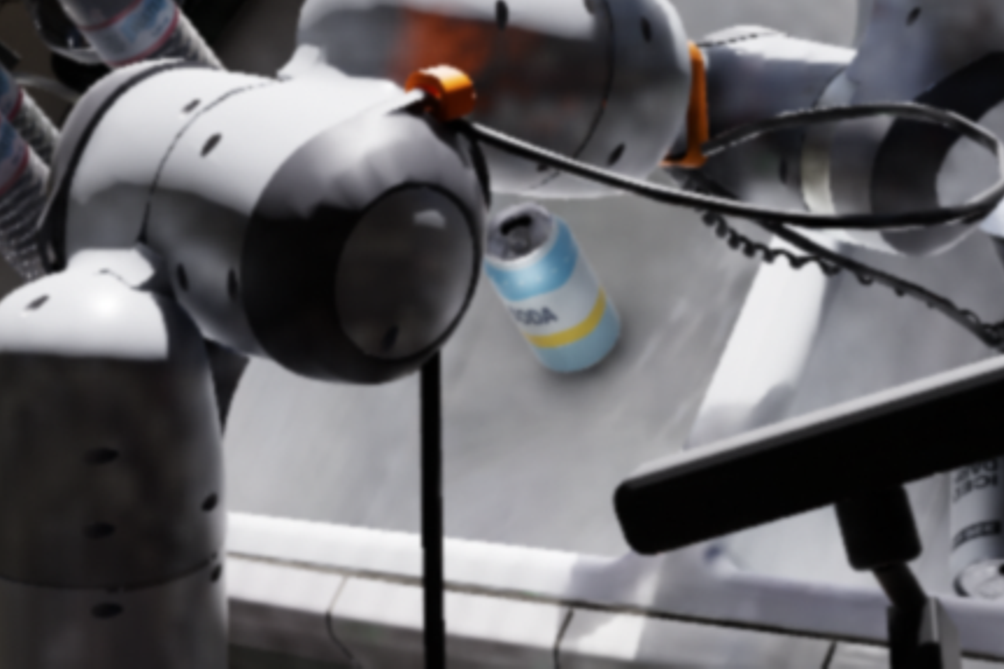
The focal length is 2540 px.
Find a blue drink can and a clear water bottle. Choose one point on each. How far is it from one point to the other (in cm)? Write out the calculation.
Blue drink can: pixel (534, 241), depth ≈ 174.3 cm
Clear water bottle: pixel (152, 19), depth ≈ 171.8 cm
Gap in the image plane ≈ 30.1 cm
Depth gap = 174.3 - 171.8 = 2.5 cm
Total distance = √(gap in the image plane² + depth gap²) = √(30.1² + 2.5²) = 30.2 cm
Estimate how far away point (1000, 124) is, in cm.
125.1
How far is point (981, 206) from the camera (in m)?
1.022
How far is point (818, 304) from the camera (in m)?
1.410
